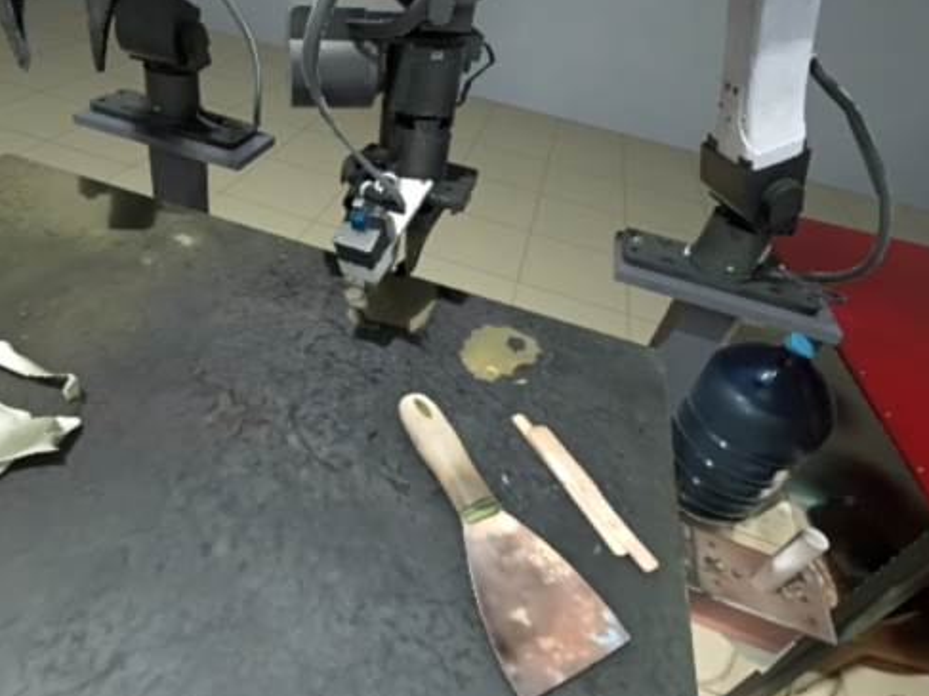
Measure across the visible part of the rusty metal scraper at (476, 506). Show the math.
Real span ≈ 19.1 cm
Endpoints: (410, 395), (577, 673)
Span in pixels = √((577 - 410)² + (673 - 395)²) = 324 px
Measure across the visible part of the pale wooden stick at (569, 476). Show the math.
Real span ≈ 13.1 cm
Endpoints: (519, 413), (646, 571)
Span in pixels = √((646 - 519)² + (571 - 413)²) = 203 px
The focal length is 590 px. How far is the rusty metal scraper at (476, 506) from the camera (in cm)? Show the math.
Depth = focal length × real span / span in pixels = 590 × 19.1 / 324 = 34.8 cm
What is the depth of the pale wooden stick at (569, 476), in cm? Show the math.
Depth = focal length × real span / span in pixels = 590 × 13.1 / 203 = 38.1 cm
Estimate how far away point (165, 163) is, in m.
0.74
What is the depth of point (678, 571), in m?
0.37
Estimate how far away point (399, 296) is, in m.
0.55
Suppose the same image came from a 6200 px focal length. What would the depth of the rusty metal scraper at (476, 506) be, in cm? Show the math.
Depth = focal length × real span / span in pixels = 6200 × 19.1 / 324 = 365.5 cm
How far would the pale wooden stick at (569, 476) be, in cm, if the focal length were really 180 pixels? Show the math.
Depth = focal length × real span / span in pixels = 180 × 13.1 / 203 = 11.6 cm
